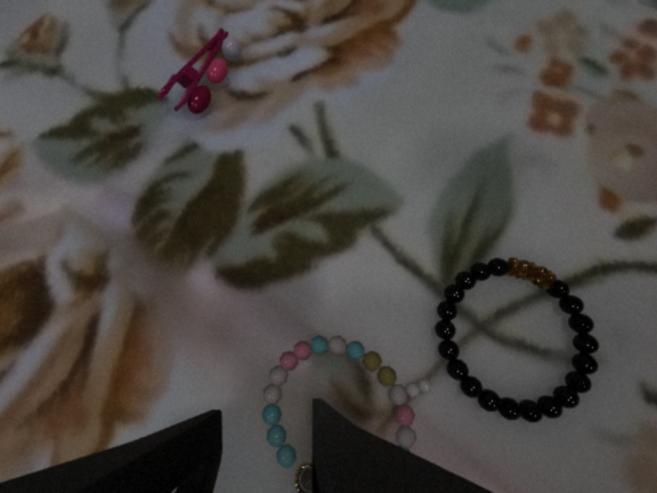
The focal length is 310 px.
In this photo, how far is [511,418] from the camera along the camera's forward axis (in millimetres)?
117

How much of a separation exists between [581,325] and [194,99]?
0.193 meters

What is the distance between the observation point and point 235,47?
0.154 m

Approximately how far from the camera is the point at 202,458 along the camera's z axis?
0.072 m

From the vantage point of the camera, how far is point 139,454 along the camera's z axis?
0.160 feet

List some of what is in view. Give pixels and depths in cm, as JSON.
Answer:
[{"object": "pink hair clip", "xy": [201, 97], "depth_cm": 14.6}, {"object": "black bead bracelet", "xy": [540, 273], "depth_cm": 13.1}, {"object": "pastel bead bracelet", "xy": [317, 347], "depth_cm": 12.0}]

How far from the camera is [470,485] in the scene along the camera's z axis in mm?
33

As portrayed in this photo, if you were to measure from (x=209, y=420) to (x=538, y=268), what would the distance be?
5.21 inches

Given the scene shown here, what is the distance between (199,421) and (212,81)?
0.492ft

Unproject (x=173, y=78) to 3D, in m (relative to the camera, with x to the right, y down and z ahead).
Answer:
(-0.072, -0.078, 0.139)

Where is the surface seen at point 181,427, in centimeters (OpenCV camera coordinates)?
(-3.2, 3.9, 6.6)

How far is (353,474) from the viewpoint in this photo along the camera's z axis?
3.5 centimetres

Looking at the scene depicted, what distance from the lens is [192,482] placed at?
2.85 inches

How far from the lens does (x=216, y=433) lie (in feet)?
0.270

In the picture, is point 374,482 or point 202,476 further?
point 202,476

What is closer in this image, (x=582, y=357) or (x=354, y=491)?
(x=354, y=491)

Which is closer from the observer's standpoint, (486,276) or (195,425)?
(195,425)
